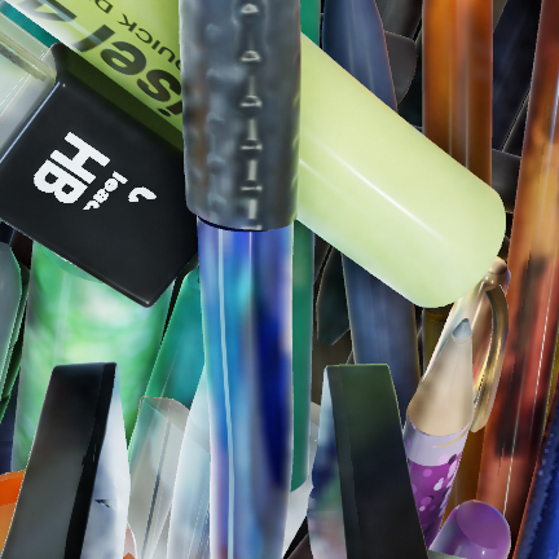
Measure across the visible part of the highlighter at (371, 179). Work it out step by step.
Real span ≈ 1.6 cm
Opposite edges: (323, 239), (414, 128)
Span in the image = √((414 − 323)² + (239 − 128)²) = 144 px
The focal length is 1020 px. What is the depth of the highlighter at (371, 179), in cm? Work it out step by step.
Depth = focal length × real span / span in the image = 1020 × 1.6 / 144 = 11.3 cm
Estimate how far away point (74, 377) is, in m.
0.109
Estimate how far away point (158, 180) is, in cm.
10.9
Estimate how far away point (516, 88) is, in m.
0.146
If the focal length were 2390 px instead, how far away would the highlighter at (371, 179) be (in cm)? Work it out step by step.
Depth = focal length × real span / span in the image = 2390 × 1.6 / 144 = 26.6 cm
